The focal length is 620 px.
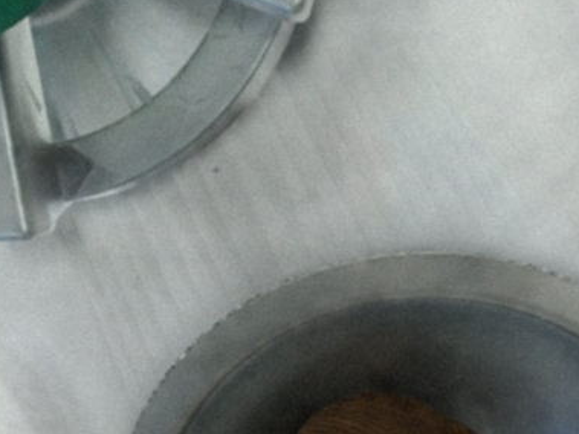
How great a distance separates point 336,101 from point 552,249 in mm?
61

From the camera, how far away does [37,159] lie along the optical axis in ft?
0.44

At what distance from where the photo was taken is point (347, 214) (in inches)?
5.71

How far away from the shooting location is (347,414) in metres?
0.17

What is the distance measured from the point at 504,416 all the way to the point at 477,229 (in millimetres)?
95

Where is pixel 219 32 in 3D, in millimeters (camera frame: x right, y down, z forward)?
(-14, -38, 132)

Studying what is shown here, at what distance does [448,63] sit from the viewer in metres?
0.14

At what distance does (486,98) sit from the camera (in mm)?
136

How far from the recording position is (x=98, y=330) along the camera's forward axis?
0.522 feet

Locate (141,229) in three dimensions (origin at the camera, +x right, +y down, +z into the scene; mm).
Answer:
(-35, 3, 153)

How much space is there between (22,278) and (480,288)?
11.2 centimetres

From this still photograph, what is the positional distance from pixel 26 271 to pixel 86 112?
0.04 meters

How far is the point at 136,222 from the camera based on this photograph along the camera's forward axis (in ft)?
0.50

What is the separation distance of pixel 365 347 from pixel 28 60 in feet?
0.42

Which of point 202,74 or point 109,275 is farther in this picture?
point 109,275

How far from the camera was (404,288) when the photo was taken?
0.14 metres

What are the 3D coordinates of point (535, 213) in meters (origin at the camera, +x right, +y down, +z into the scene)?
(0.057, -0.001, 0.138)

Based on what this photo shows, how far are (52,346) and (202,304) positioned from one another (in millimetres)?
41

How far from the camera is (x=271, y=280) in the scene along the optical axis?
0.15 m
